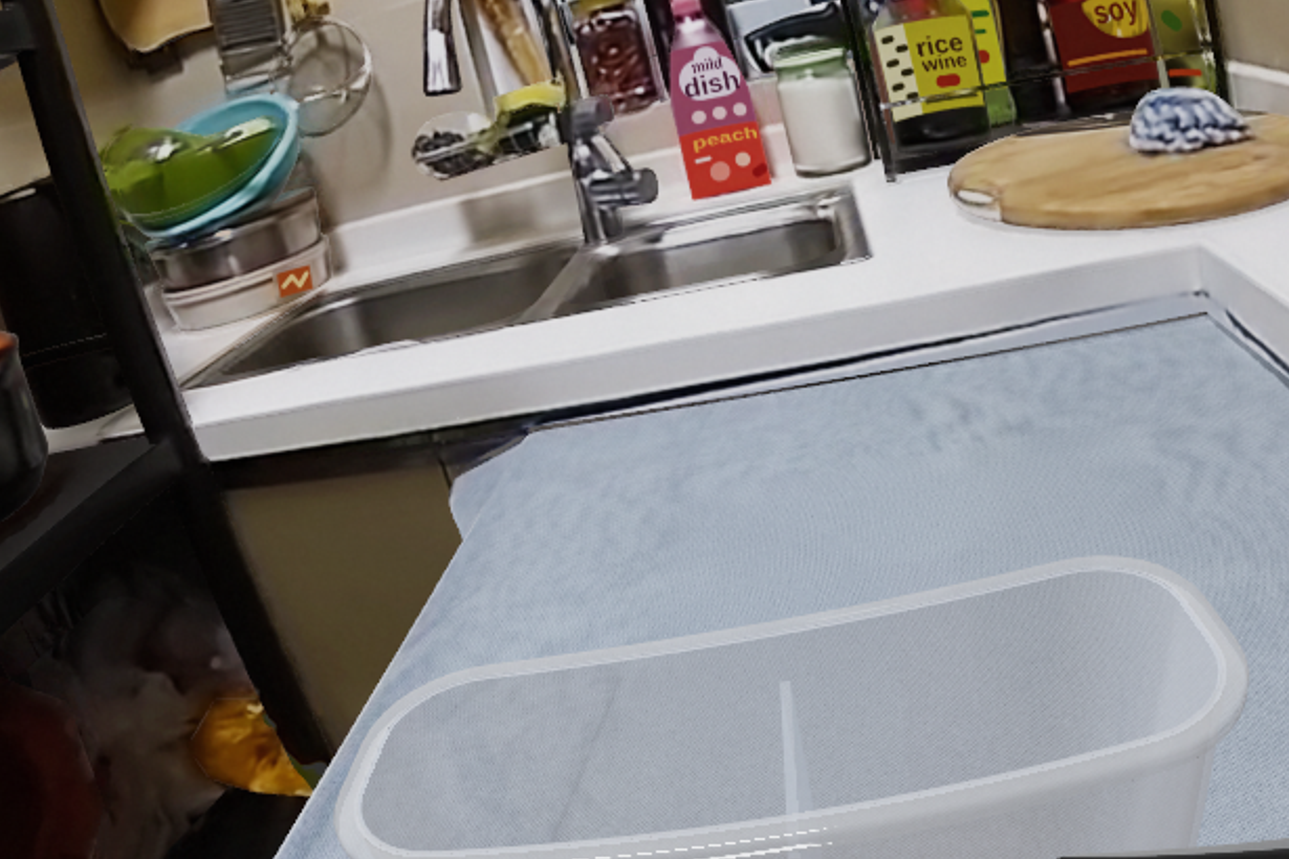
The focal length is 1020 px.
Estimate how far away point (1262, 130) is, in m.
0.74
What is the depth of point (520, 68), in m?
1.32
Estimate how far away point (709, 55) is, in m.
1.15
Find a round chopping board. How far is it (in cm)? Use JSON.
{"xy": [1032, 179], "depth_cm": 78.5}
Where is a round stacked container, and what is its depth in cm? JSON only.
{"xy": [235, 267], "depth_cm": 123.5}
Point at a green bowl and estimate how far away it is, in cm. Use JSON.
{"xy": [250, 168], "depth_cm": 117.8}
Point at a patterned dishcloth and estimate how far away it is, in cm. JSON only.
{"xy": [1178, 109], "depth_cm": 75.5}
